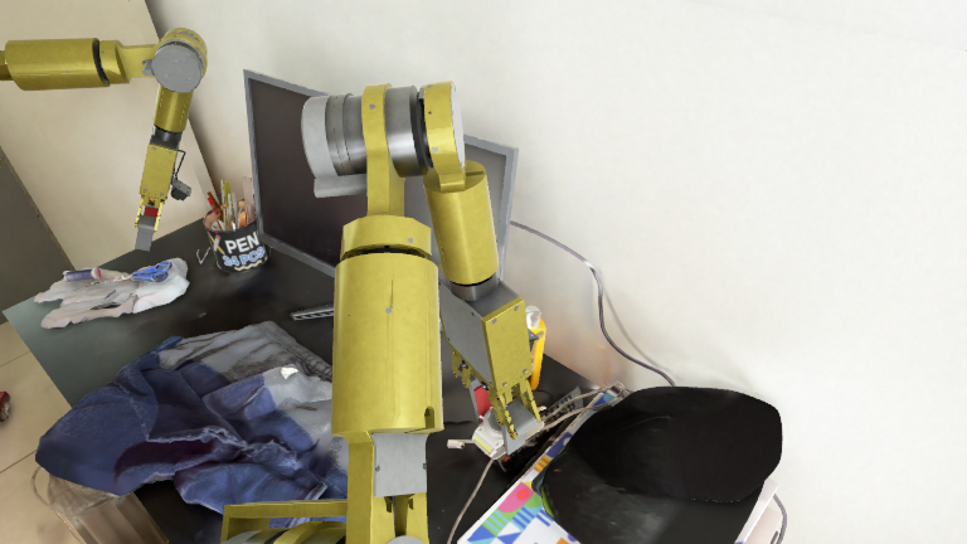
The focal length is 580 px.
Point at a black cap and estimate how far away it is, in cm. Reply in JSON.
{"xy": [693, 438], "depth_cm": 64.0}
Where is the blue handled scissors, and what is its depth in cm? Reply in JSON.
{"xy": [154, 270], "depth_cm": 107.1}
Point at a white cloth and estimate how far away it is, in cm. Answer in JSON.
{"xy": [90, 304], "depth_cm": 103.7}
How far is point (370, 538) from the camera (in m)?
0.307
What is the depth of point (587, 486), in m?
0.623
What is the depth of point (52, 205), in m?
1.930
